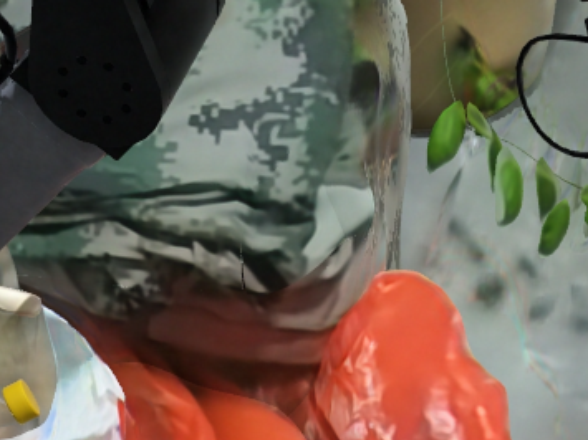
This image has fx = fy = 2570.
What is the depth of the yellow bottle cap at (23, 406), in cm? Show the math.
Real size ≈ 2.5 cm
Edge pixels: (12, 383), (30, 419)
Size in the image = √((30 − 12)² + (419 − 383)²) = 40 px
Distance = focal length × real size ÷ size in the image = 2570 × 2.5 ÷ 40 = 160.6 cm
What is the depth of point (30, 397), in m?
1.620
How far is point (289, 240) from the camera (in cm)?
175.8
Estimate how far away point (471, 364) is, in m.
1.871
